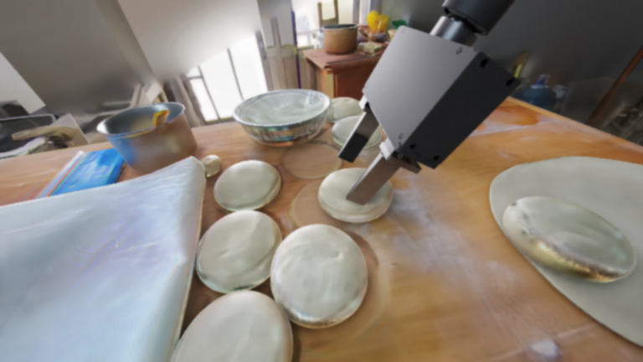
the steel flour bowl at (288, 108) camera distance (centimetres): 52.0
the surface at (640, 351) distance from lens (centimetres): 18.1
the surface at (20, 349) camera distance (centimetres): 16.4
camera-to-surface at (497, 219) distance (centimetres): 28.4
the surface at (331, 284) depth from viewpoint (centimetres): 20.3
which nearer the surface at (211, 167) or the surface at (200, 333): surface at (200, 333)
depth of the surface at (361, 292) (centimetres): 20.9
